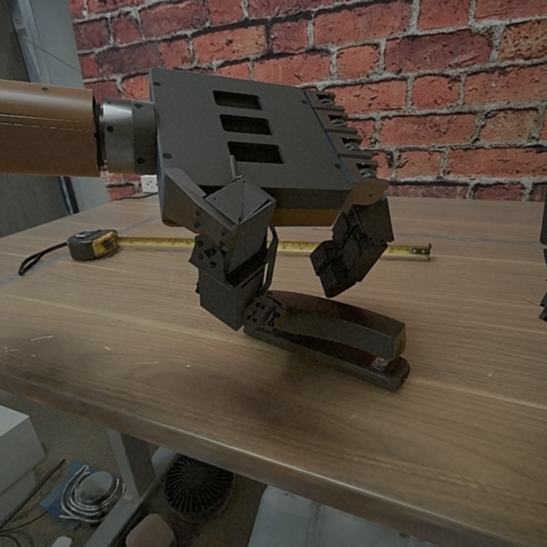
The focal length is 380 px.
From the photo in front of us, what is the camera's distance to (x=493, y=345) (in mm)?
341

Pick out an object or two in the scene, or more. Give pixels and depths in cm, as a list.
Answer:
- tape measure (93, 249): 58.3 cm
- black stapler (379, 340): 28.8 cm

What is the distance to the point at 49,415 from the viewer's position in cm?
149.2

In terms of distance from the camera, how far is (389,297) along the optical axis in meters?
0.43

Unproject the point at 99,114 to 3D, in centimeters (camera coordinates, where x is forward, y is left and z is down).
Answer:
(22.3, 10.3, -9.4)

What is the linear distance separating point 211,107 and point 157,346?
22.8 cm

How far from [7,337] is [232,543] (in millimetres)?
924

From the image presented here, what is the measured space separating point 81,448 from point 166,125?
4.763 feet

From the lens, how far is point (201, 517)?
1045mm

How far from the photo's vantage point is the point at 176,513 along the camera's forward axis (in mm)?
1055

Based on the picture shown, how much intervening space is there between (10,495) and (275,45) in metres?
1.50

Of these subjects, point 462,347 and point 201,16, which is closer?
point 462,347

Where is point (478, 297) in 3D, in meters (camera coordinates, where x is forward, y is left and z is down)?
(0.422, -0.229, 0.027)

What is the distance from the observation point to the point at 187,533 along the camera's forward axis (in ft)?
3.45

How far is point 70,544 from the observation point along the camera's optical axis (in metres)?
1.01

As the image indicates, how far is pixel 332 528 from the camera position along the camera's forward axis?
96.3 centimetres

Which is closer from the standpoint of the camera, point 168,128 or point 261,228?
point 261,228

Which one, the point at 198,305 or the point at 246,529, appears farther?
the point at 246,529
